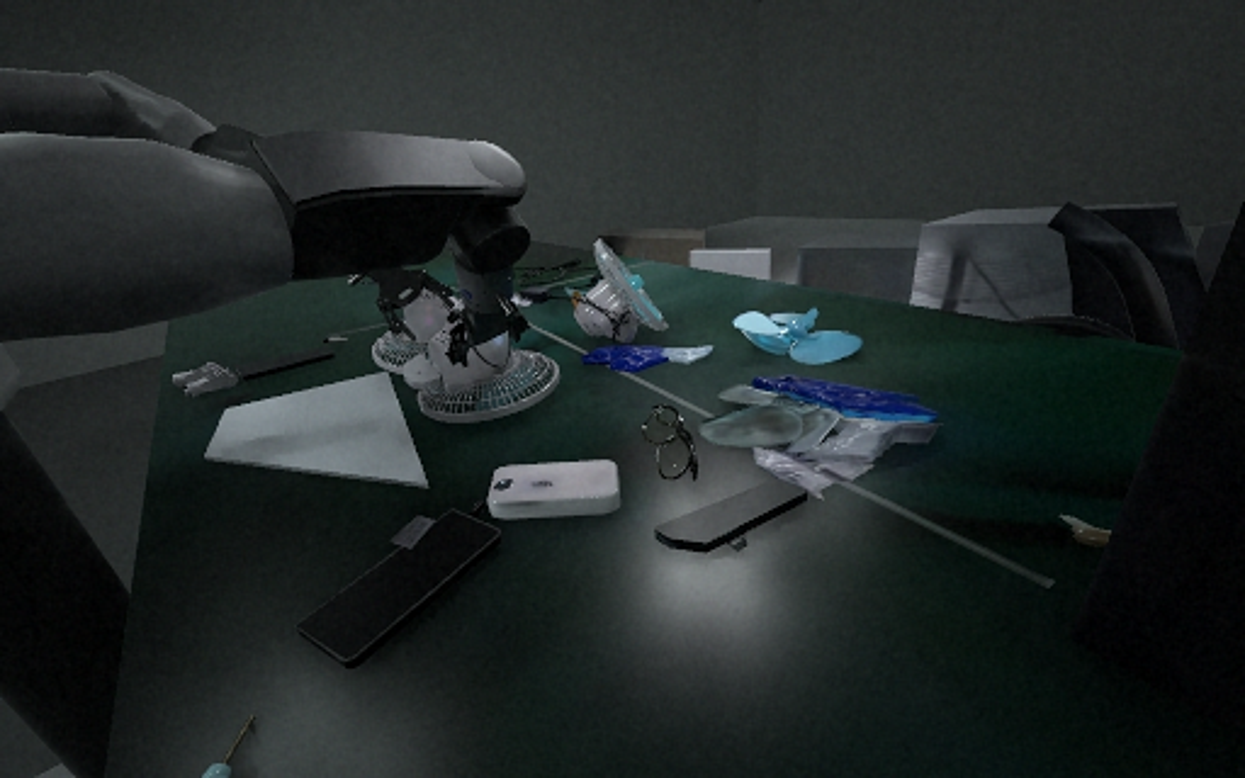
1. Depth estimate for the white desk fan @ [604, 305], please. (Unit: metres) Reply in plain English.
Around 0.942 m.
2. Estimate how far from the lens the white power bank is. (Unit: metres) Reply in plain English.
Maybe 0.499 m.
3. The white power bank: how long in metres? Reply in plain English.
Looks like 0.135 m.
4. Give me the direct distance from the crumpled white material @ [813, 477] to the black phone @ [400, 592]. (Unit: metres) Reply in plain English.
The distance is about 0.401 m.
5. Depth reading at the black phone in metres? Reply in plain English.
0.417 m.
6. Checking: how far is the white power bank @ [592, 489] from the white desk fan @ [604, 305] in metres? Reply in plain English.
I'd say 0.513 m.
